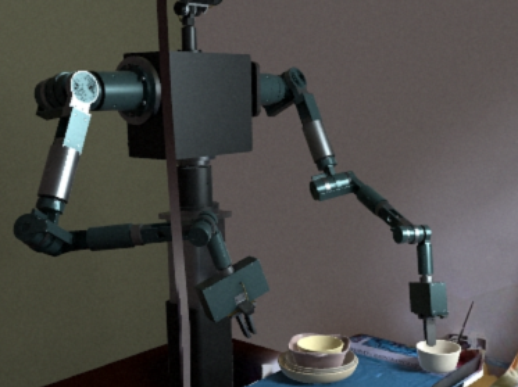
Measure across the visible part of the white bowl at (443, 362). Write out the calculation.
Actual size ≈ 10.2 cm
Edge pixels: (418, 356), (459, 356)
Size in pixels = 459 − 418 = 41 px
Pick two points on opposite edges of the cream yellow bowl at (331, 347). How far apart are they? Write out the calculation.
Actual size ≈ 11.7 cm
Edge pixels: (297, 344), (343, 344)
Size in pixels = 343 − 297 = 46 px
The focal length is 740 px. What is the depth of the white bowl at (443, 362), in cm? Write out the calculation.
Distance from the camera = focal length × actual size / size in pixels = 740 × 10.2 / 41 = 184.1 cm
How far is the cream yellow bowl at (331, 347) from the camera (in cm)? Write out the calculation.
Distance from the camera = focal length × actual size / size in pixels = 740 × 11.7 / 46 = 188.2 cm
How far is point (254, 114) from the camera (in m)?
2.101
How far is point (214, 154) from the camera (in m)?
1.981
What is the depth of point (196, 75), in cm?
189.4
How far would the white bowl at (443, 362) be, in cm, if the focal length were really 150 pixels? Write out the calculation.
Distance from the camera = focal length × actual size / size in pixels = 150 × 10.2 / 41 = 37.3 cm
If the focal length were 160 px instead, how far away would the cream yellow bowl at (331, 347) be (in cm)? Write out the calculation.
Distance from the camera = focal length × actual size / size in pixels = 160 × 11.7 / 46 = 40.7 cm
